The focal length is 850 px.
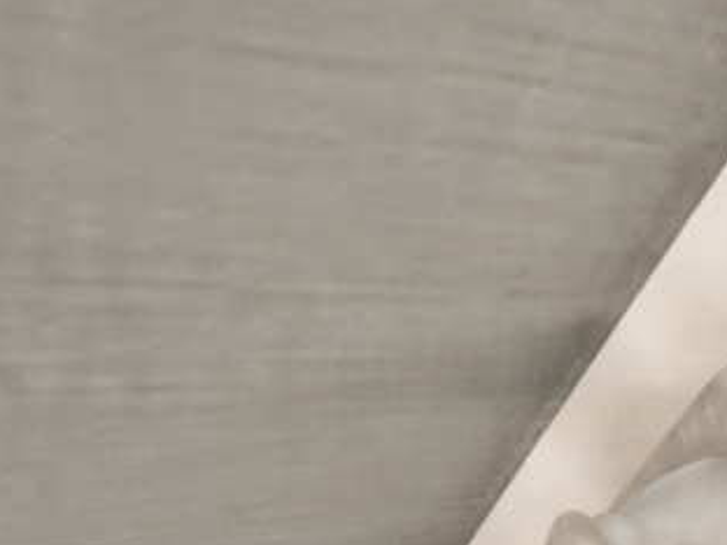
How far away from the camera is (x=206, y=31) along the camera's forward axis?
133 millimetres

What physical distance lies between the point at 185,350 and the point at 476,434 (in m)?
0.094

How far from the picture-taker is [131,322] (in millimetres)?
172

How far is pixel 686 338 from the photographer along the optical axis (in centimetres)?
19.8

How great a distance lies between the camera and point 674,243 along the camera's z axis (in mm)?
202

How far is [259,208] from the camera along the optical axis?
16.1 centimetres

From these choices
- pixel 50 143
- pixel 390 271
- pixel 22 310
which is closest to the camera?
pixel 50 143

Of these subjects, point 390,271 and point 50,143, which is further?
point 390,271

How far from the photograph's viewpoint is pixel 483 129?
16.3cm

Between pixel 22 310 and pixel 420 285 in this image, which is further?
pixel 420 285

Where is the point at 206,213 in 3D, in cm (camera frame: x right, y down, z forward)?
(-2.7, -1.1, 15.8)

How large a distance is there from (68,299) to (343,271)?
0.164 ft

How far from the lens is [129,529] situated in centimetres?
21.8

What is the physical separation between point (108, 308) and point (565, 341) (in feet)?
0.374

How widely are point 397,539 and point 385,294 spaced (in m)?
0.110

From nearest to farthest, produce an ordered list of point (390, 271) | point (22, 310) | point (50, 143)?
point (50, 143)
point (22, 310)
point (390, 271)

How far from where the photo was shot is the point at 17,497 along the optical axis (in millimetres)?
197

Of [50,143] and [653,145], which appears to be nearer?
[50,143]

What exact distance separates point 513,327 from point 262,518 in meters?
0.082

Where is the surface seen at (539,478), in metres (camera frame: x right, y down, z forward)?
(0.051, 0.059, 0.247)

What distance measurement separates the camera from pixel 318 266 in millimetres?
176

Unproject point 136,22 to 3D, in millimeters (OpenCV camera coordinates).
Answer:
(-33, -37, 129)

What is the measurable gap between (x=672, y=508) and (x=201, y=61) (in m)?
0.111
